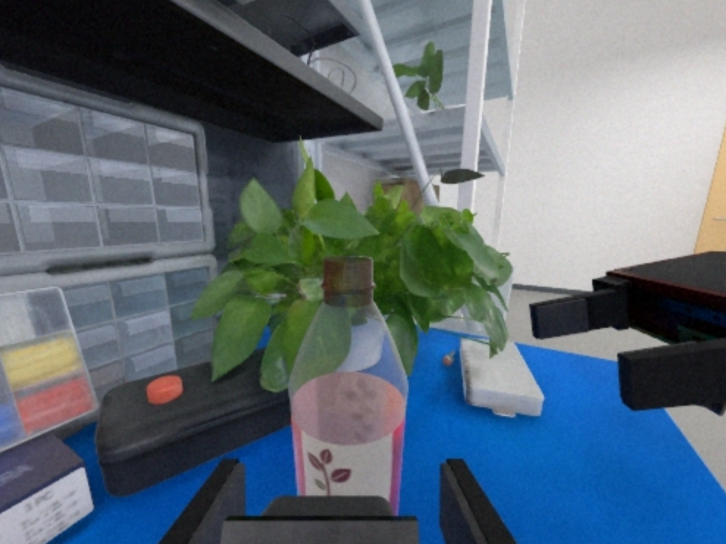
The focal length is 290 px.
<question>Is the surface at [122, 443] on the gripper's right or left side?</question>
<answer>Left, that's it.</answer>
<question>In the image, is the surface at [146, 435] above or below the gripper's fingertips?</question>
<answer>The surface at [146, 435] appears above the gripper's fingertips in the image.</answer>
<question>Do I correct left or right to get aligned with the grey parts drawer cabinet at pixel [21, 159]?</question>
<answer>It's left for the grey parts drawer cabinet at pixel [21, 159].</answer>
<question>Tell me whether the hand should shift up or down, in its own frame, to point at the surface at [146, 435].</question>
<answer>For pointing at the surface at [146, 435], the required vertical shift in the gripper frame is down.</answer>
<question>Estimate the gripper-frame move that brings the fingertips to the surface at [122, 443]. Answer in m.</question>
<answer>In the end effector's own frame, reaching the surface at [122, 443] takes a move of 0.192 m left, 0.056 m down and 0.127 m forward.</answer>
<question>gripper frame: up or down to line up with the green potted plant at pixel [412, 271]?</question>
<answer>In the end effector's frame, the vertical direction toward the green potted plant at pixel [412, 271] is up.</answer>
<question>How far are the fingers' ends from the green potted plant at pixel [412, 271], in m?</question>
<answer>It's 0.218 m.</answer>
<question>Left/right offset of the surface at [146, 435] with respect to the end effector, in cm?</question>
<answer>Roughly 17.8 cm left for the surface at [146, 435].</answer>
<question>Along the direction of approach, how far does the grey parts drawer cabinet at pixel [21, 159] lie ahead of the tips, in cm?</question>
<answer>Something like 16.3 cm.</answer>
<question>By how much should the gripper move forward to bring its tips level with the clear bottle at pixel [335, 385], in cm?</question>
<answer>The clear bottle at pixel [335, 385] is 1.8 cm ahead.</answer>
